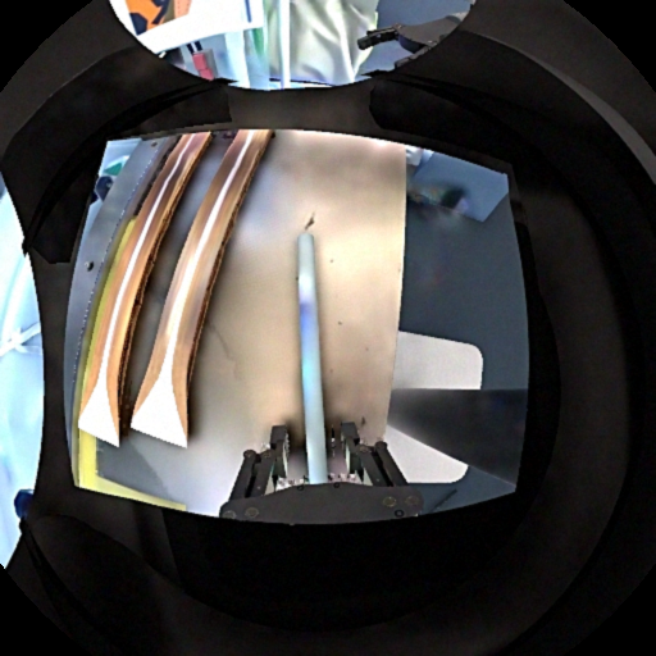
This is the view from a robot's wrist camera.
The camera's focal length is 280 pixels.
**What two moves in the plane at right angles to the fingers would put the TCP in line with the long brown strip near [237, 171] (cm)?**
6.2 cm left, 18.2 cm up

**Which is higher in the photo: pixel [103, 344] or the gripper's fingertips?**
pixel [103, 344]

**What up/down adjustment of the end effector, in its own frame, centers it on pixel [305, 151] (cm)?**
20.7 cm up

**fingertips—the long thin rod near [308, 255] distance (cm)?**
12.5 cm

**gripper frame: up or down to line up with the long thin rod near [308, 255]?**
up

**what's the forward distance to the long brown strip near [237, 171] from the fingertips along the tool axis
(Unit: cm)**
11.7 cm

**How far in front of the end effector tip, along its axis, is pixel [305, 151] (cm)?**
14.7 cm

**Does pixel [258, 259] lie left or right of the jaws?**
left

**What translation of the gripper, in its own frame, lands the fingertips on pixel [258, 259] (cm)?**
3.9 cm left, 10.0 cm up, 8.5 cm forward

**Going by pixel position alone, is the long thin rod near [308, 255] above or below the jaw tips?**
above

